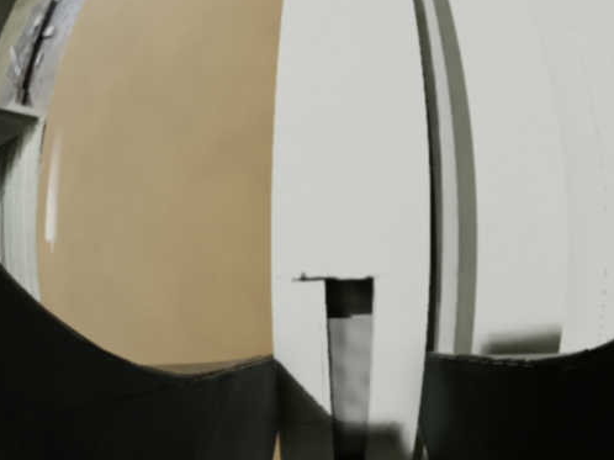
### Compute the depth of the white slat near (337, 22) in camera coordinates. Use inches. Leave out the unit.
3.3

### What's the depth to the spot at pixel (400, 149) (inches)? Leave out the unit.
3.2

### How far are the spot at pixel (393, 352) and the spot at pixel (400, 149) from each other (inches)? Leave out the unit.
2.2

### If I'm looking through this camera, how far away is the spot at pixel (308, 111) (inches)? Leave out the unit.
3.3

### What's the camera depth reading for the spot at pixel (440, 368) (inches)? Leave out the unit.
2.6

